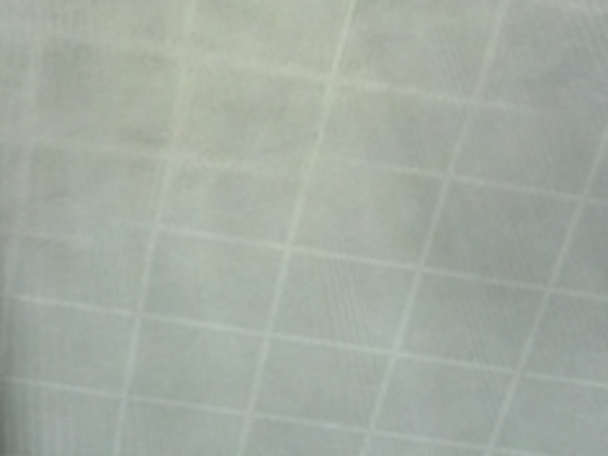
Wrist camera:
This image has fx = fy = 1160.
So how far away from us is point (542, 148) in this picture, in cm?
38.6 cm.
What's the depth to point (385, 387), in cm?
44.1 cm.
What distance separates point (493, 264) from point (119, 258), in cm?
13.0 cm.
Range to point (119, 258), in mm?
404 mm.
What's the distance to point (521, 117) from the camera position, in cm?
37.9 cm.
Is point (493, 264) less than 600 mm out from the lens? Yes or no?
Yes.
